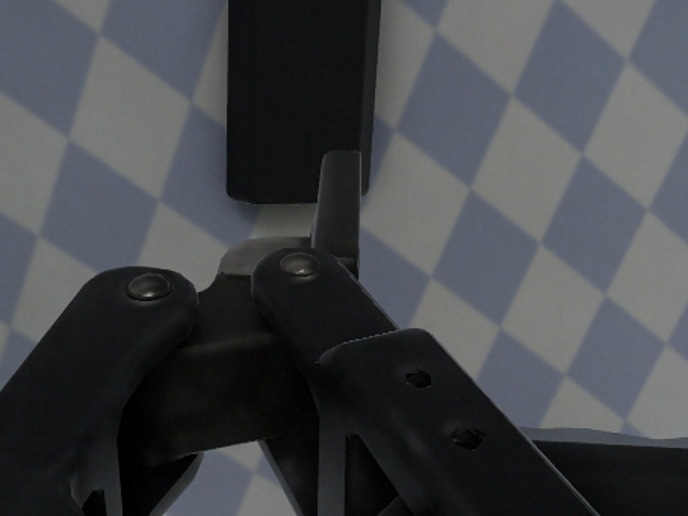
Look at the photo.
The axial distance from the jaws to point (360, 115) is 115 mm.
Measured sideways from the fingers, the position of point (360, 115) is 33 mm left.
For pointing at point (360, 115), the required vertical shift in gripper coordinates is down.
